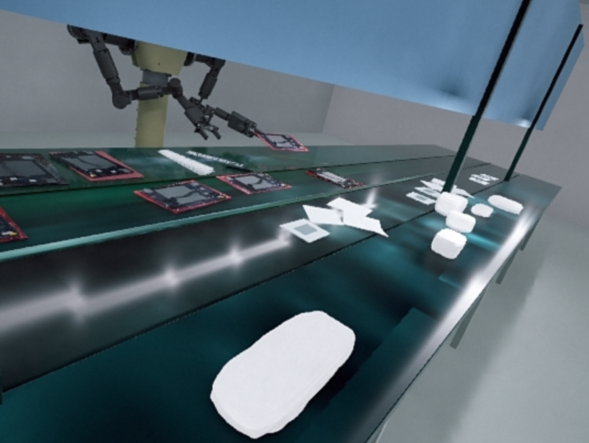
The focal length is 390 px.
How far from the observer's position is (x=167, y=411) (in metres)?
0.57

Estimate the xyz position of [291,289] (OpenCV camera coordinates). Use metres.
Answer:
(-0.007, 0.171, 0.967)

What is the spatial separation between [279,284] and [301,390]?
36.9cm

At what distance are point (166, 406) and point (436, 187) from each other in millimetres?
2270

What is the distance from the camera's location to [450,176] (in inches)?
76.91

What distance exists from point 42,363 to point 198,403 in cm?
25.4

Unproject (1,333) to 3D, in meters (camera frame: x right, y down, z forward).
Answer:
(-0.484, 0.185, 0.642)

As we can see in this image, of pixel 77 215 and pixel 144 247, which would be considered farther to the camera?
pixel 77 215

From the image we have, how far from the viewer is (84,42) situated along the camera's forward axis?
6.076 ft

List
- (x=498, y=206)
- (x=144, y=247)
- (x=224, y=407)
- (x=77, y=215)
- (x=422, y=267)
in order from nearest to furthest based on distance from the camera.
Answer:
(x=224, y=407), (x=144, y=247), (x=77, y=215), (x=422, y=267), (x=498, y=206)

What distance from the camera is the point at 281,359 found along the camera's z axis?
0.68 metres

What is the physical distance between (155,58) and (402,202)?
1485 mm

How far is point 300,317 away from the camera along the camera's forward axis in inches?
31.37

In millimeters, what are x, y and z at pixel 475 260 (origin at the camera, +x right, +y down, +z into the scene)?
(693, 150, 1464)

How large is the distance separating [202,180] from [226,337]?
94.6 cm

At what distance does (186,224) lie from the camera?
116.7 centimetres

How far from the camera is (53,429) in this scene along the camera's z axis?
0.51 metres

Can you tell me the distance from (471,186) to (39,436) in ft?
9.68

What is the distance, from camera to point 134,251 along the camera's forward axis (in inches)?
37.93

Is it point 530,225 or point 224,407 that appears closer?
point 224,407

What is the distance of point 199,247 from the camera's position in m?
1.06

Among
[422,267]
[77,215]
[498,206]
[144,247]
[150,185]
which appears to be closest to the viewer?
[144,247]

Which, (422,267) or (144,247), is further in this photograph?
(422,267)
